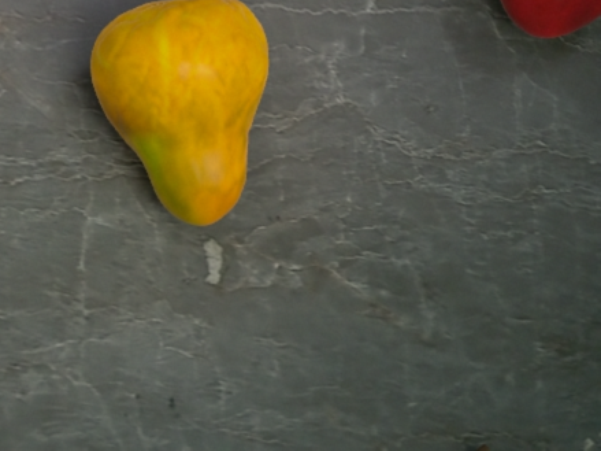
The yellow-orange fruit @ (181, 118) is roughly 2.4 inches across.
Measured from the camera, the yellow-orange fruit @ (181, 118) is 44.0 inches away.
